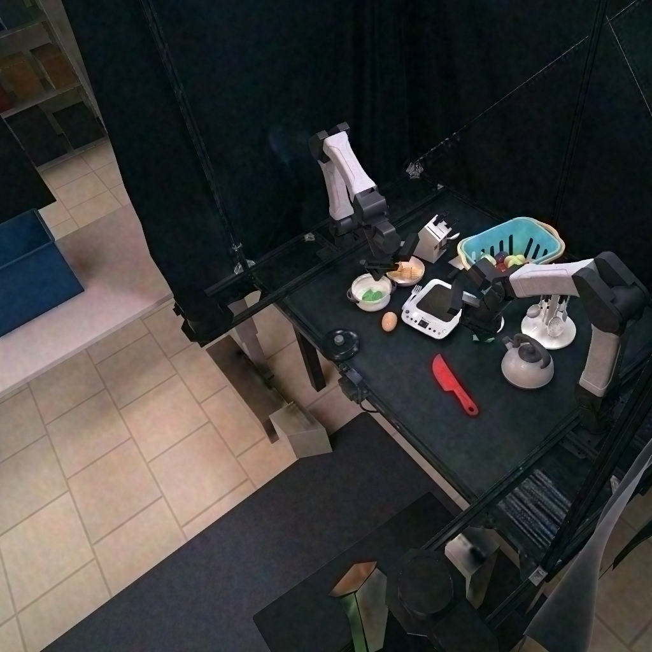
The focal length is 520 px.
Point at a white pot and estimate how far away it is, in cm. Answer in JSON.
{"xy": [382, 285], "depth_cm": 157.0}
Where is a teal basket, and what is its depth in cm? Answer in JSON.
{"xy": [490, 236], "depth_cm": 150.2}
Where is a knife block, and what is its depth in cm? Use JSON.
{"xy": [435, 241], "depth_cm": 154.4}
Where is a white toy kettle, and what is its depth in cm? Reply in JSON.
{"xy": [524, 375], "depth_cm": 126.1}
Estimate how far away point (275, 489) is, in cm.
202.5
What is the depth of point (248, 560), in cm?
186.8
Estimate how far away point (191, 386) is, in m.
2.423
